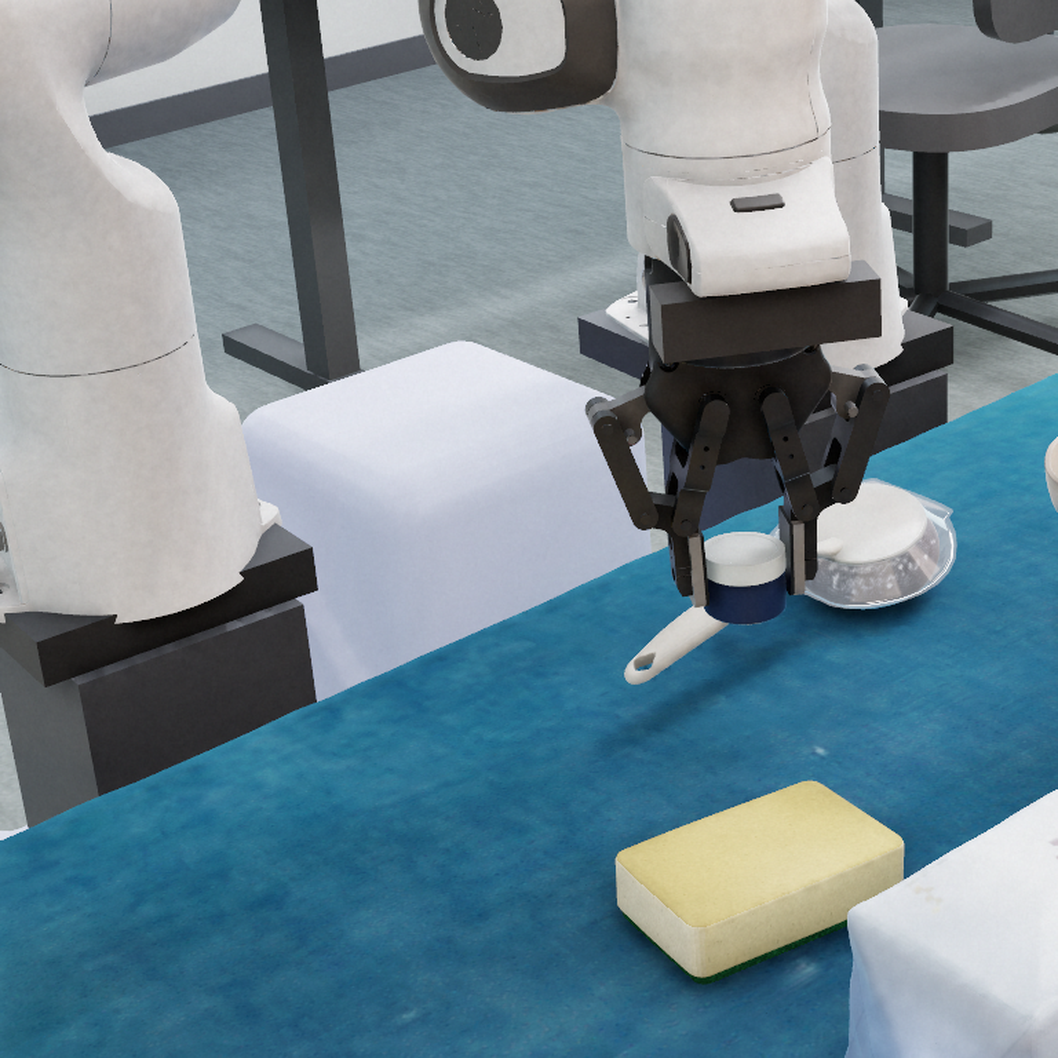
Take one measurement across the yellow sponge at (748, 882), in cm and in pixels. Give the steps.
Physical span ≈ 11.7 cm
Opposite edges: (636, 928), (888, 827)
Span in the image = √((888 - 636)² + (928 - 827)²) = 271 px
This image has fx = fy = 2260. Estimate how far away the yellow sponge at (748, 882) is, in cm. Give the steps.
Depth = focal length × physical span / span in the image = 2260 × 11.7 / 271 = 97.6 cm
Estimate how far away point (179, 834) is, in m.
1.08
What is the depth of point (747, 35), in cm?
89.4
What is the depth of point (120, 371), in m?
1.20
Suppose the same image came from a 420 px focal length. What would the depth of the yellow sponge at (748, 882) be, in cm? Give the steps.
Depth = focal length × physical span / span in the image = 420 × 11.7 / 271 = 18.1 cm
